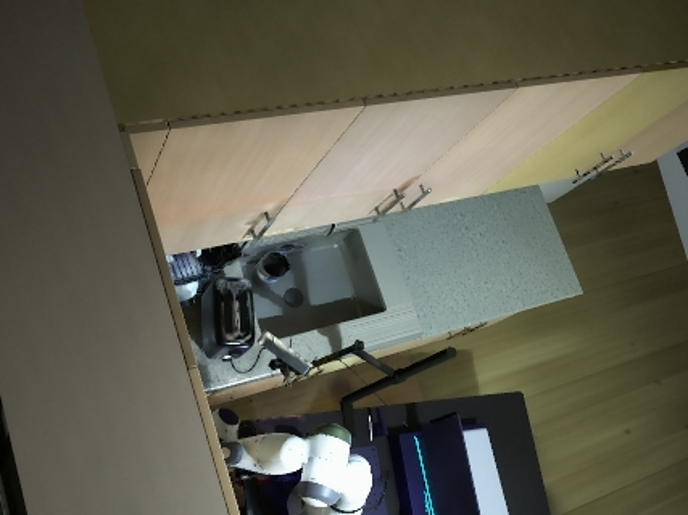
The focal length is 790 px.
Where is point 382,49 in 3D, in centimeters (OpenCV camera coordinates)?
(8.3, -44.9, 170.5)

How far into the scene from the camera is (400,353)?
13.214 feet

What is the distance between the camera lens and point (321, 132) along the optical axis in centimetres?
169.3

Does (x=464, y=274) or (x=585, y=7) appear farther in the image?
(x=464, y=274)

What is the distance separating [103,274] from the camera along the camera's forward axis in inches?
51.24

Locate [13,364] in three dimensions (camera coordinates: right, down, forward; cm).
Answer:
(-50.6, 16.4, 120.0)

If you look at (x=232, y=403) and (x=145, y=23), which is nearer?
(x=145, y=23)

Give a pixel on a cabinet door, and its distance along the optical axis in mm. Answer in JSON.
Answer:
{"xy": [369, 156], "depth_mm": 1943}

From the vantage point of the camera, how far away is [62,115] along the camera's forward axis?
4.485ft

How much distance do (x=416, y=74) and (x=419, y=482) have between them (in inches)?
62.77

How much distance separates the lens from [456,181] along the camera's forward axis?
2.413 m

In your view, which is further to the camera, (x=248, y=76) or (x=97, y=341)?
(x=248, y=76)

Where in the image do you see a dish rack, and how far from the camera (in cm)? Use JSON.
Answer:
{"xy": [226, 259], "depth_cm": 243.7}

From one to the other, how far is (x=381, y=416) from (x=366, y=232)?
75.1cm

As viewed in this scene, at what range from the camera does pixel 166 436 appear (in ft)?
4.112

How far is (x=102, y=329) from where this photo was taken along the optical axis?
127.0 cm

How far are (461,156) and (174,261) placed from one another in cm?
96.3

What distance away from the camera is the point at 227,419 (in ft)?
7.642

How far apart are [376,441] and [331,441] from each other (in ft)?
2.758

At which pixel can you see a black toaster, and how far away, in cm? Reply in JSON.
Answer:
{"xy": [234, 325], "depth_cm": 259.8}
